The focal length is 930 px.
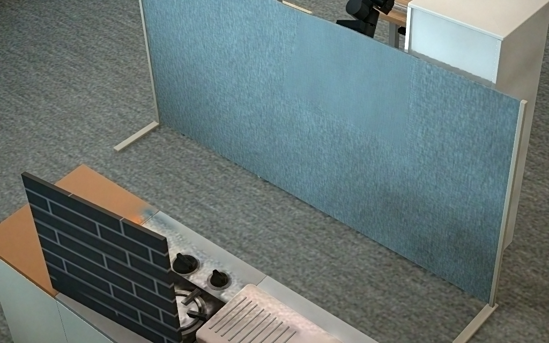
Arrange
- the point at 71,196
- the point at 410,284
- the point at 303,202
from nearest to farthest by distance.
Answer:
the point at 71,196, the point at 410,284, the point at 303,202

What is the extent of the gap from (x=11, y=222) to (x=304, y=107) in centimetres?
101.3

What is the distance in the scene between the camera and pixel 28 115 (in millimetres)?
3818

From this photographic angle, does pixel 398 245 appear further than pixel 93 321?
Yes

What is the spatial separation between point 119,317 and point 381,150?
104.4cm

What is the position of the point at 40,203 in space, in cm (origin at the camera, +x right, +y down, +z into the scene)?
(-54.0, 7.5, 215.4)

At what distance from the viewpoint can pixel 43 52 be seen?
418.9 cm

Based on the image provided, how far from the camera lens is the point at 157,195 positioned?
11.146 feet

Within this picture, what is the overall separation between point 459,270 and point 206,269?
923 mm

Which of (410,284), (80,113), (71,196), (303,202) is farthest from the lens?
(80,113)

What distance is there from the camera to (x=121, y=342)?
2225 mm

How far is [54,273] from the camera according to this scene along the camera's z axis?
231.2 cm

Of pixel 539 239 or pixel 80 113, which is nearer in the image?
pixel 539 239

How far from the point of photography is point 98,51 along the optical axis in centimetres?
417.4

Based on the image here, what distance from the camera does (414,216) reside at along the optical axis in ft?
9.666

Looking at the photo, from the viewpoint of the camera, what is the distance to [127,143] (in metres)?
3.627

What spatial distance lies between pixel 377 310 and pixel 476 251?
36.2 cm

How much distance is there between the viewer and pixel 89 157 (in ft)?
11.773

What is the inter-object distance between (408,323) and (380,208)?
38.9cm

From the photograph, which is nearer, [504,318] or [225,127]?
[504,318]

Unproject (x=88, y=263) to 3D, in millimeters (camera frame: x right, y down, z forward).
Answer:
(-434, 216, 2183)

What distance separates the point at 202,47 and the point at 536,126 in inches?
52.86

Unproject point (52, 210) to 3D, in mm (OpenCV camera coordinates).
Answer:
(-508, 90, 2139)
